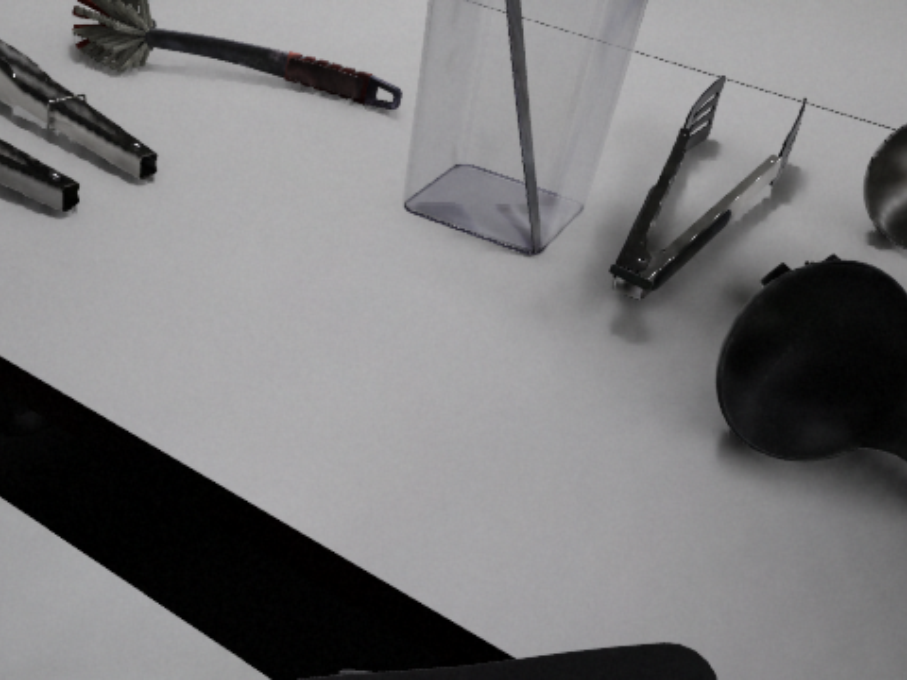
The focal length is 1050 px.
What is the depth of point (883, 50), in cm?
115.6
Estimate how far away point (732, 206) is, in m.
0.676
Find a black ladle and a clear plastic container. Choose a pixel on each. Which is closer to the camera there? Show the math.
Black ladle: pixel (822, 357), depth ≈ 50.7 cm
Clear plastic container: pixel (526, 91), depth ≈ 58.1 cm
Depths: 50.7 < 58.1
Closer to the camera: black ladle
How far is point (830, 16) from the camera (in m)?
1.262
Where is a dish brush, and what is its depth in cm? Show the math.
Pixel: (123, 25)
Opposite edges: (71, 28), (341, 65)
Apparent size = √((341 - 71)² + (65 - 28)²) = 273 px
True size ≈ 20.8 cm
Depth = focal length · true size / apparent size = 1050 · 20.8 / 273 = 80.0 cm
